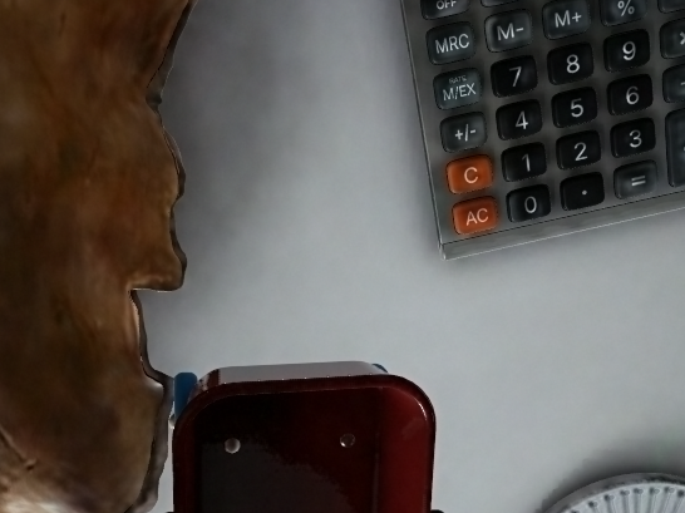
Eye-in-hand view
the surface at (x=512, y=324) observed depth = 27 centimeters
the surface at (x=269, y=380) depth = 13 centimeters
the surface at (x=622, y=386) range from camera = 28 centimeters
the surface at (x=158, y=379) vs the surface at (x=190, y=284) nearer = the surface at (x=158, y=379)
